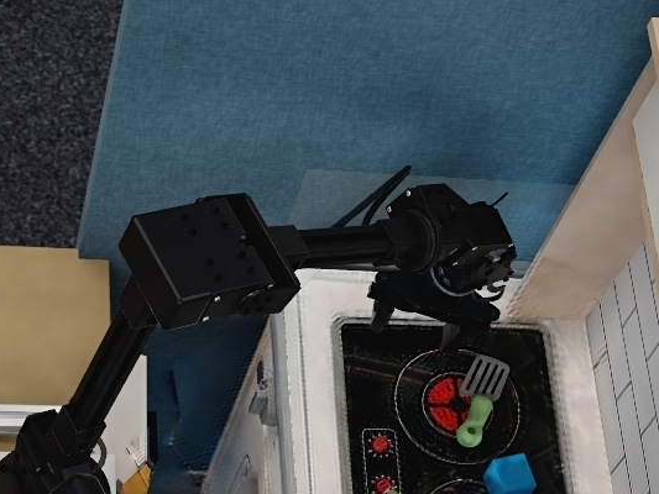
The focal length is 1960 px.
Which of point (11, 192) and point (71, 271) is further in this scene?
point (11, 192)

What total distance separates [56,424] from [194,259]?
21.0cm

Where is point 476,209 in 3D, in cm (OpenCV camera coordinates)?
(10.6, -2.7, 141.2)

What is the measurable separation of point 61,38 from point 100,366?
1167 mm

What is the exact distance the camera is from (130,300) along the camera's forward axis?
1244mm

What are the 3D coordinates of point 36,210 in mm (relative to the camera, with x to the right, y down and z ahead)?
(-340, -42, 2275)

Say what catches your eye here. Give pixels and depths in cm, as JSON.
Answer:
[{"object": "spatula", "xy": [479, 408], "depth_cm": 161.9}]

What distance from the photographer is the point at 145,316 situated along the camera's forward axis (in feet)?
4.071

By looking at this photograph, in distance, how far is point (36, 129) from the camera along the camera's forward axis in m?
2.334

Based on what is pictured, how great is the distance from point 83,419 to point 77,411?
0.019 meters

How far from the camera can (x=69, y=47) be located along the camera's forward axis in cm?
240.7

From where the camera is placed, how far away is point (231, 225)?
4.113ft

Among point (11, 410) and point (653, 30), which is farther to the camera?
point (11, 410)

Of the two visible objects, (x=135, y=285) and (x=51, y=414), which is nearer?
(x=135, y=285)

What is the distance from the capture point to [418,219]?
1.364 meters

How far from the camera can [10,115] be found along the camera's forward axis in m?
2.336

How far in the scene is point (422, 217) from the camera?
4.474 ft

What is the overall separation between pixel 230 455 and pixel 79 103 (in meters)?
0.637
